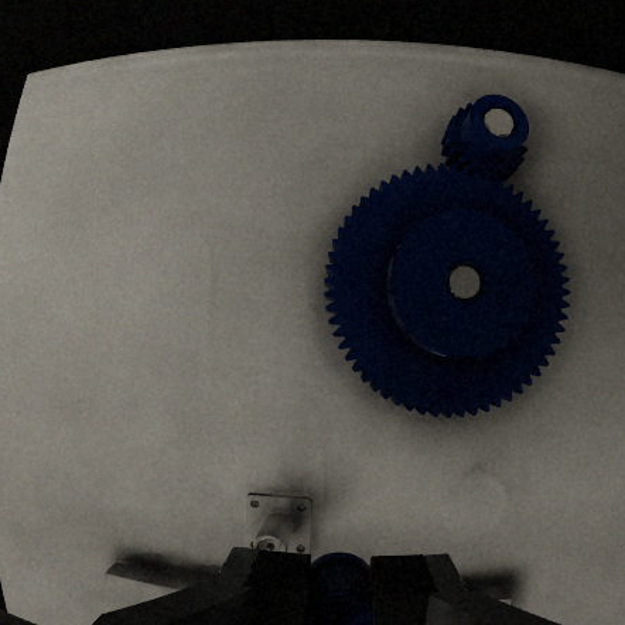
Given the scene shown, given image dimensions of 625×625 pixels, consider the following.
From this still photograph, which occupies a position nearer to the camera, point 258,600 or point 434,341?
point 258,600

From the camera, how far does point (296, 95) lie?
12.1 cm

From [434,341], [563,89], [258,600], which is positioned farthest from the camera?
[563,89]

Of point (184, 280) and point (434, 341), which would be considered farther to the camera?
point (184, 280)

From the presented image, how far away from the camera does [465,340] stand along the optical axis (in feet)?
0.31

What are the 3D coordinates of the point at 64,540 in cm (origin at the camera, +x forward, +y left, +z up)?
(11.7, 7.8, -7.3)

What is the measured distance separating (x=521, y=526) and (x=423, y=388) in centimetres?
5.4

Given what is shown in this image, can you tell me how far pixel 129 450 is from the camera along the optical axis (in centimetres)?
11.7

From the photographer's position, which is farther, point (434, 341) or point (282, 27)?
point (282, 27)

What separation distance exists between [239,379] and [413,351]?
0.04m

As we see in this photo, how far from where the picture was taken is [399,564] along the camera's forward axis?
0.233ft

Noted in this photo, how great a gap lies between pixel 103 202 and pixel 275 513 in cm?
10.0

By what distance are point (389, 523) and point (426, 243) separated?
7.3 cm

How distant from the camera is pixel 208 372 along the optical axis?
0.12 m

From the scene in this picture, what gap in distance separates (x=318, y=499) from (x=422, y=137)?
0.334ft

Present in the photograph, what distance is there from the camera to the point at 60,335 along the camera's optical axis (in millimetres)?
121

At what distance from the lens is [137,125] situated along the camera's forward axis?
0.405ft

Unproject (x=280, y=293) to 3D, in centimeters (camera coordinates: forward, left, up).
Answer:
(11.7, 0.8, 0.5)

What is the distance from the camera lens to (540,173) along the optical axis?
0.376ft

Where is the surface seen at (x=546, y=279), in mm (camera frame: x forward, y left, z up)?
(103, -58, 8)

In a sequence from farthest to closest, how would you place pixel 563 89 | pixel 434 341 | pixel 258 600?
1. pixel 563 89
2. pixel 434 341
3. pixel 258 600

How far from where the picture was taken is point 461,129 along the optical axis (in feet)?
0.35
